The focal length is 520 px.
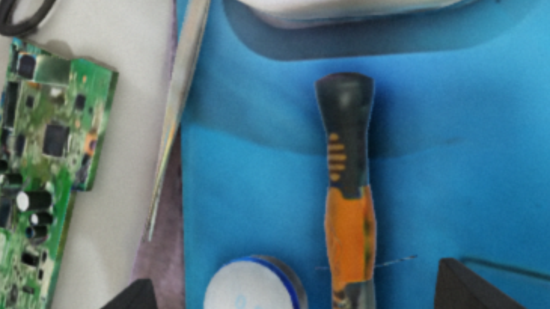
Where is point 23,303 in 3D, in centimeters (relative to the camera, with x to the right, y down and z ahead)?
(-11.1, 6.6, 24.3)

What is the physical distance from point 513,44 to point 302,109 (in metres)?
0.07

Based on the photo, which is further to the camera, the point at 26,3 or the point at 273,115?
the point at 26,3

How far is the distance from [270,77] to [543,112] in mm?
87

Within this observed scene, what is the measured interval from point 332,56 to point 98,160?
11.4 centimetres

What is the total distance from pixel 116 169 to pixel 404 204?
0.12 m

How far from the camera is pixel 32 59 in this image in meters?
0.22

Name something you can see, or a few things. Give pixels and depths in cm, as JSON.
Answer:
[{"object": "green circuit board", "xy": [53, 106], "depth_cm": 23.4}]

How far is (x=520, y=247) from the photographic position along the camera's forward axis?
141 mm

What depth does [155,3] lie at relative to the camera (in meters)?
0.21

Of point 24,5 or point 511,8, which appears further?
point 24,5

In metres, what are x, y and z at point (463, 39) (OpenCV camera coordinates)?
(0.055, -0.034, 0.149)

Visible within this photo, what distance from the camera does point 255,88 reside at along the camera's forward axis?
18.3 centimetres

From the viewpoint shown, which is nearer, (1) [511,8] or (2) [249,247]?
(1) [511,8]

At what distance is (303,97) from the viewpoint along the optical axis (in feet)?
0.57

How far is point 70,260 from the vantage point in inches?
9.24

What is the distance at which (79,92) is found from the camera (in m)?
0.23

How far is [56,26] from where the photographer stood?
24.0 cm
